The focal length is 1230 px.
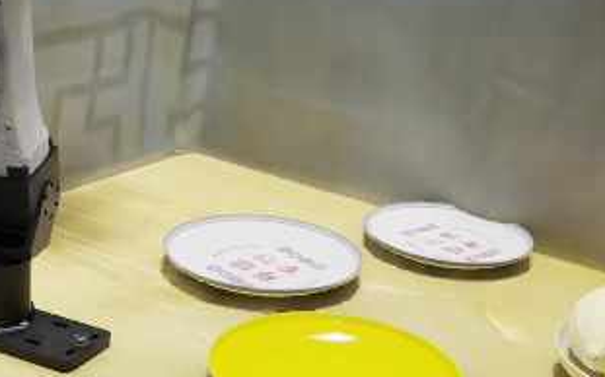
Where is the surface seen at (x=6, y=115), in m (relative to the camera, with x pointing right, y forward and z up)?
(-0.229, 0.944, 0.056)

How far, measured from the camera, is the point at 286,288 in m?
1.164

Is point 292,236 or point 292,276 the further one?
point 292,236

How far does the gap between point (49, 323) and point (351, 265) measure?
1.045 ft

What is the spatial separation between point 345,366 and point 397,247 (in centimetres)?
29.1

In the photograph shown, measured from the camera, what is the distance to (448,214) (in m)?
1.390

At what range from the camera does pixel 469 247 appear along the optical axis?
1318mm

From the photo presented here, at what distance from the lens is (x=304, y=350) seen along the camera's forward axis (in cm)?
104.3

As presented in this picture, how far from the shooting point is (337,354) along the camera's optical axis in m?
1.043

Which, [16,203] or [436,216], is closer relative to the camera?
[16,203]

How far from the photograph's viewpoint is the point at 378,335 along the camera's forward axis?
1.059 m

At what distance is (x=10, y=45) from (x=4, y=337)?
243mm

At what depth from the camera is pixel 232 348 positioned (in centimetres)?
101.1

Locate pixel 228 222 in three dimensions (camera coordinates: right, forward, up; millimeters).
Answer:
(-77, 1283, -36)

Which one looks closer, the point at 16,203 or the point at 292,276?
the point at 16,203

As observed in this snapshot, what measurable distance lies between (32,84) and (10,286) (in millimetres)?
166

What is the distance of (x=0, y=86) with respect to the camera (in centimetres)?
93.1
